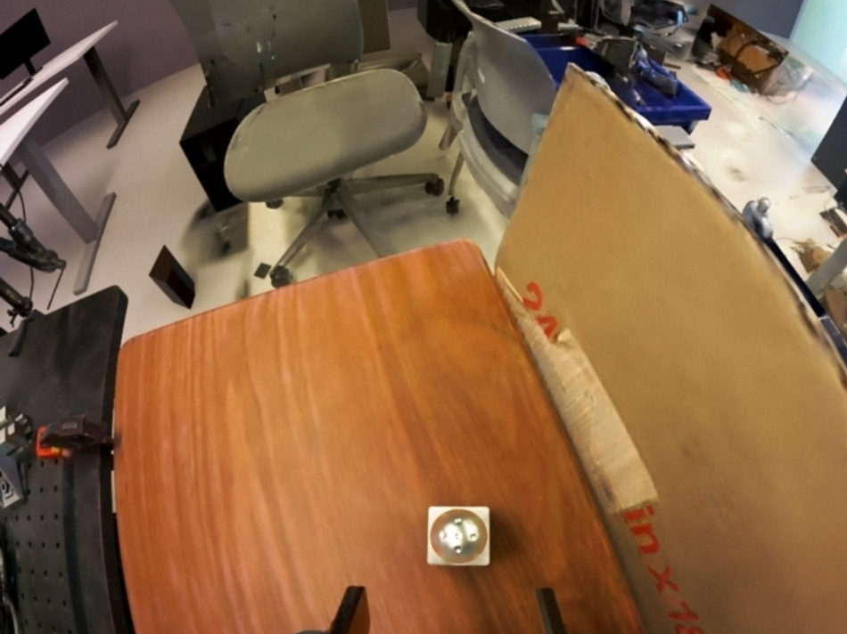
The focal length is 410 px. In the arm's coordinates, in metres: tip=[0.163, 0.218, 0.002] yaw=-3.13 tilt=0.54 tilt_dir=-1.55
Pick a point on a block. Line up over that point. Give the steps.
Block: at (448, 531)
Spot straight below the gripper: (453, 579)
Error right in the image ≈ -0.002 m
Error up in the image ≈ 0.029 m
Image right, in the arm's axes = (cos(yaw), sin(yaw)) = (cos(-3.13), sin(-3.13)) = (-1.000, -0.012)
Image up, in the arm's axes = (-sin(yaw), cos(yaw)) = (0.012, -1.000)
Move = error right × image right + error up × image up = -0.002 × (-1.000, -0.012) + 0.029 × (0.012, -1.000) = (0.002, -0.029) m
Goal = tip + move = (0.163, 0.218) + (0.002, -0.029) = (0.165, 0.189) m
Distance to move = √(0.002² + (-0.029)²) = 0.029 m
Lined up before moving (within 0.02 m)? 0.029 ≥ 0.02, so no
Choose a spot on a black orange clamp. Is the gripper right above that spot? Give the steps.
Black orange clamp: at (65, 430)
Spot straight below the gripper: (453, 579)
Error right in the image ≈ -0.302 m
Error up in the image ≈ 0.055 m
Image right, in the arm's axes = (cos(yaw), sin(yaw)) = (cos(-3.13), sin(-3.13)) = (-1.000, -0.012)
Image up, in the arm's axes = (-sin(yaw), cos(yaw)) = (0.012, -1.000)
Move = error right × image right + error up × image up = -0.302 × (-1.000, -0.012) + 0.055 × (0.012, -1.000) = (0.303, -0.051) m
Goal = tip + move = (0.163, 0.218) + (0.303, -0.051) = (0.466, 0.167) m
Distance to move = √(0.303² + (-0.051)²) = 0.307 m
Lined up (within 0.02 m)? 0.307 ≥ 0.02, so no
